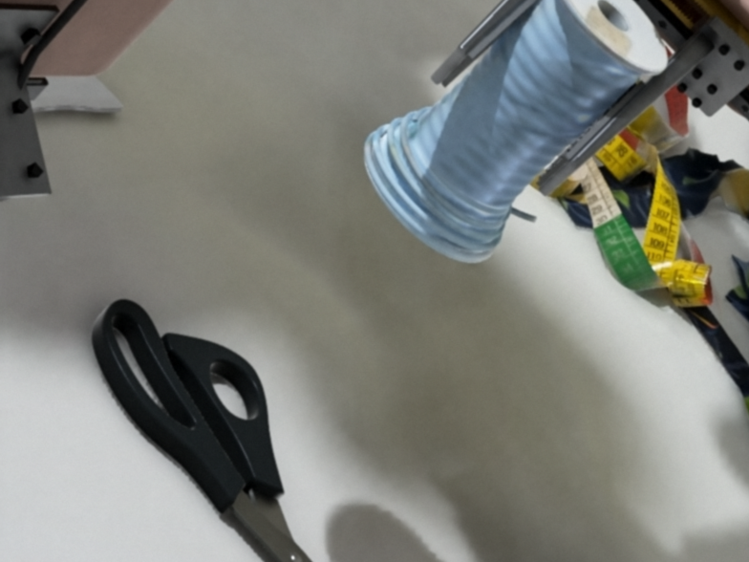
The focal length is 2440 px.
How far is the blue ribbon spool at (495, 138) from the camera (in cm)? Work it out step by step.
True size ≈ 11.8 cm
Opposite edges: (402, 223), (640, 8)
Size in pixels = √((640 - 402)² + (223 - 8)²) = 321 px
Distance from the camera = focal length × true size / size in pixels = 2440 × 11.8 / 321 = 89.7 cm
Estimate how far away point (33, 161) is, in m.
0.59
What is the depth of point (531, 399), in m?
1.19
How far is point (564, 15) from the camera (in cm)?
87.0
